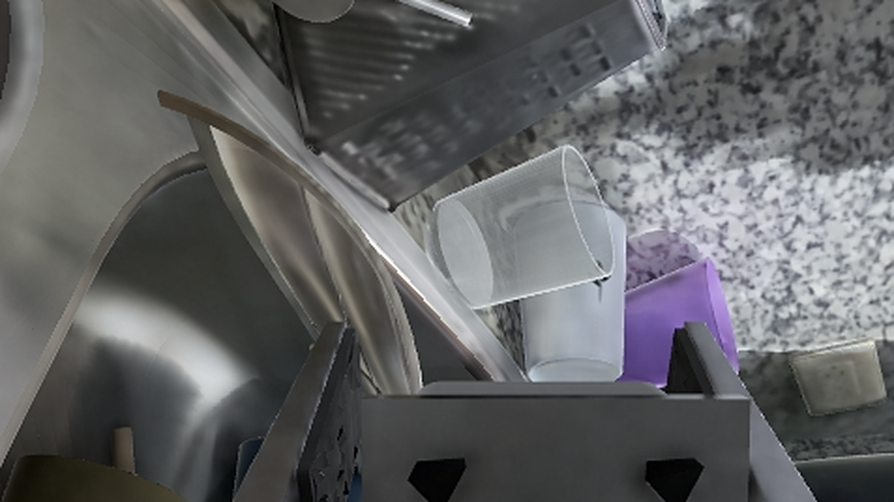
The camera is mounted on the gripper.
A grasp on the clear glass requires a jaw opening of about 3 inches.
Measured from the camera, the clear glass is 17 inches away.
